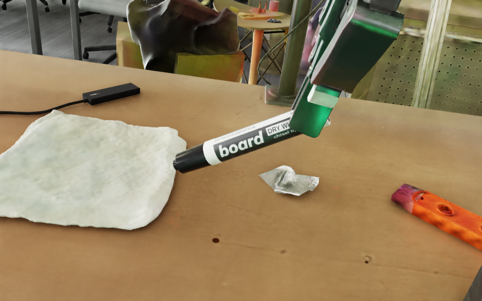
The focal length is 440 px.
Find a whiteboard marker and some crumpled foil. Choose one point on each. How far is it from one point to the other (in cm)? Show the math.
Whiteboard marker: pixel (217, 154), depth: about 31.9 cm
Crumpled foil: pixel (284, 178), depth: about 56.7 cm
Difference in the image plane: about 7.9 cm
Depth difference = 56.7 - 31.9 = 24.8 cm
Straight-line distance = sqrt(difference in the image plane^2 + depth difference^2) = sqrt(7.9^2 + 24.8^2) = 26.0 cm
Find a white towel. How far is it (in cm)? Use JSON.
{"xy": [108, 179], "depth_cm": 51.7}
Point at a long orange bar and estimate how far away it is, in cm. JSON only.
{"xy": [461, 229], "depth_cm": 50.4}
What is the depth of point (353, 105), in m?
0.819
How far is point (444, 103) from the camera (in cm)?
141.7
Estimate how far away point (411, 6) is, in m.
1.302
